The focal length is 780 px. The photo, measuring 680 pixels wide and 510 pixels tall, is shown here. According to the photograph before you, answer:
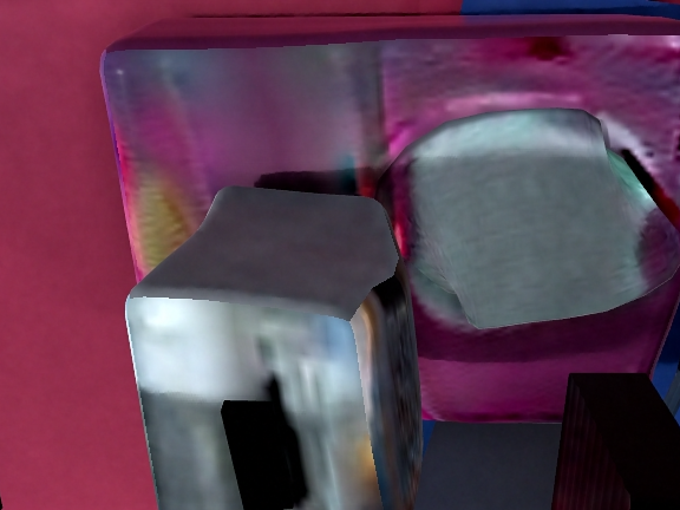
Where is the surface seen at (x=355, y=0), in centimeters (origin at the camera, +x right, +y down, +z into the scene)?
(0.3, -4.8, 14.8)

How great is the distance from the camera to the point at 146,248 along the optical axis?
0.132 meters

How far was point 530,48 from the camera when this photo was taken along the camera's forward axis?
0.118 metres

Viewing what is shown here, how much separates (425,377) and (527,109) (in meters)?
0.050

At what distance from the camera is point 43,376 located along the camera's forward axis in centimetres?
18.3

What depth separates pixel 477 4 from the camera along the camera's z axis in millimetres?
146

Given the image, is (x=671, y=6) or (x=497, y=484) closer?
(x=671, y=6)

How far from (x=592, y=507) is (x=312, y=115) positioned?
0.074m

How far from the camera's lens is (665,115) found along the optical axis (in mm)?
119

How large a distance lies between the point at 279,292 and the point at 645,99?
7.4cm

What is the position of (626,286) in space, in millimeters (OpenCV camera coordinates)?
(47, 5, 128)

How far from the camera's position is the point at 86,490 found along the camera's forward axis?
0.196 m

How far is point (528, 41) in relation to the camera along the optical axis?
0.118 metres

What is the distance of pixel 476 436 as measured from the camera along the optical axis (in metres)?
0.182

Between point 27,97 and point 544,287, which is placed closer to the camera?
point 544,287
